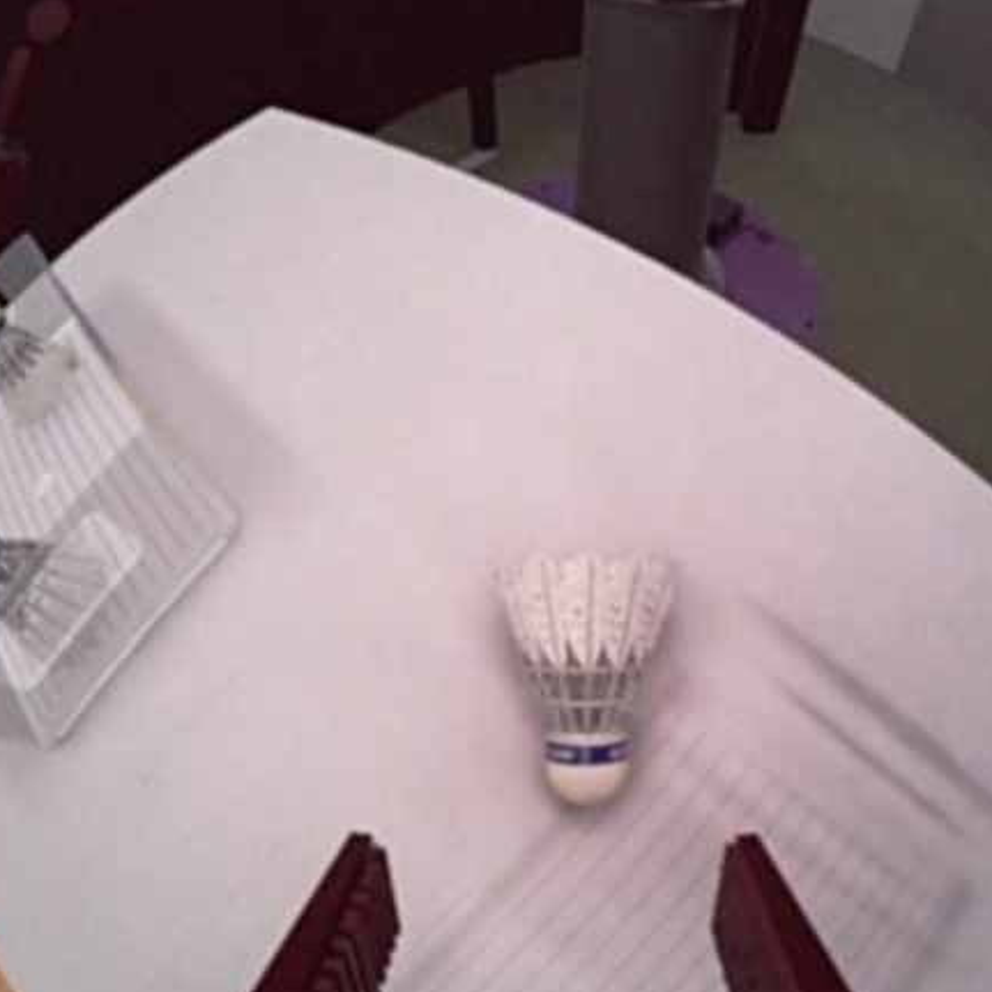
**Question:** For a student exercise: find the displacement, in the gripper frame, from the fingertips to pixel (910, 585).
**Answer:** 0.144 metres to the right; 0.021 metres up; 0.131 metres forward

**Question:** Where is the white shuttlecock located at (576, 772) left-right relative to the gripper fingers, and how far?
**Answer:** 0.006 metres to the right

**Question:** Along the approach vector, what's the offset from the TCP to the white shuttlecock located at (576, 772)?
**Answer:** 0.077 metres

